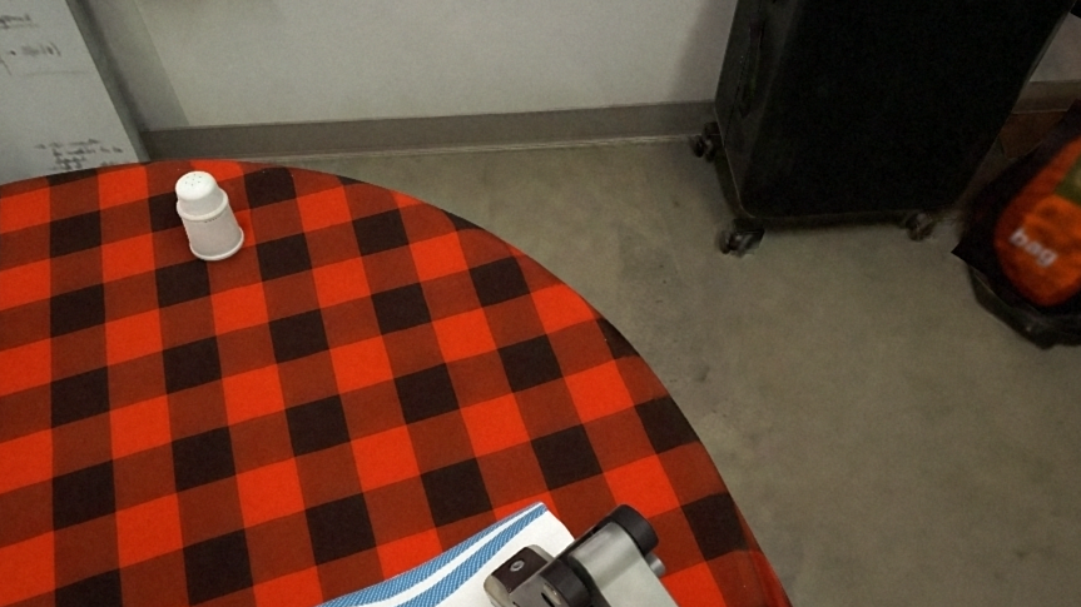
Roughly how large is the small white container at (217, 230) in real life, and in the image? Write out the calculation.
Real size ≈ 7.7 cm
Edges: (187, 174), (225, 259)
Size in pixels = √((225 − 187)² + (259 − 174)²) = 93 px
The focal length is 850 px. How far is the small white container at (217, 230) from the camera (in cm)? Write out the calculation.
Depth = focal length × real size ÷ size in pixels = 850 × 7.7 ÷ 93 = 70.4 cm
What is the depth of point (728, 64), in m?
1.582
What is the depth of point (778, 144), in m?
1.439
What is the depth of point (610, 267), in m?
1.620
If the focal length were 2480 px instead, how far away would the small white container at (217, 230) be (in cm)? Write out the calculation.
Depth = focal length × real size ÷ size in pixels = 2480 × 7.7 ÷ 93 = 205.3 cm
